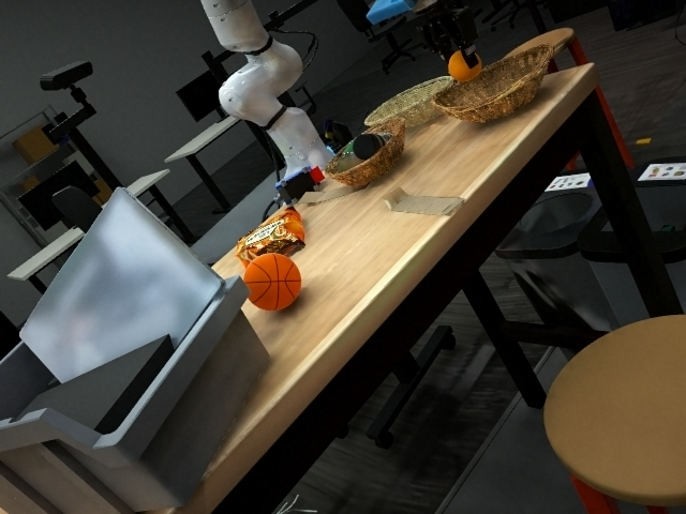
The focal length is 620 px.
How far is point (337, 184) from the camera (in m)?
1.329
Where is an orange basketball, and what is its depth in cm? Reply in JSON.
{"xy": [263, 275], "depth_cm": 88.7}
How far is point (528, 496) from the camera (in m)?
1.662
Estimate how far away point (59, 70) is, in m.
1.320
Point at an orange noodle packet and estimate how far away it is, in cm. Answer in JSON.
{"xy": [280, 240], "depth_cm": 110.7}
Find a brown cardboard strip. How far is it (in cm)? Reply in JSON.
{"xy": [343, 191], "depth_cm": 126.1}
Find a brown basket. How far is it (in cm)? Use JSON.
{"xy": [495, 100], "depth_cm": 106.3}
